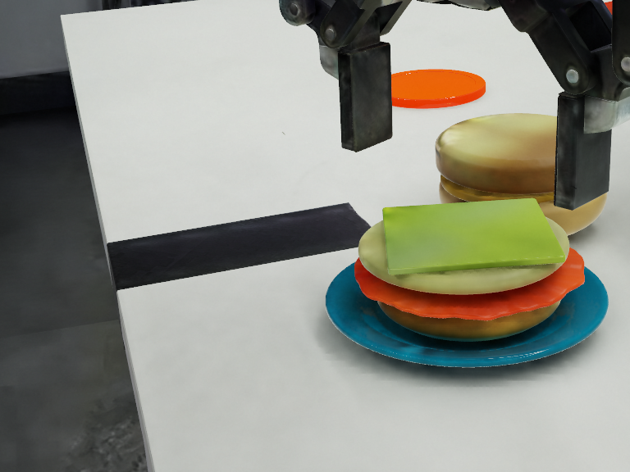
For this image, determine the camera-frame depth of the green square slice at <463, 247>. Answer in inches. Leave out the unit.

15.1

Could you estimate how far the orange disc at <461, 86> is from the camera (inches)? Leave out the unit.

26.4

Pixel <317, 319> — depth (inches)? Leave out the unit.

16.5

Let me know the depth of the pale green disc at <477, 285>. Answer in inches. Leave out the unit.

14.4

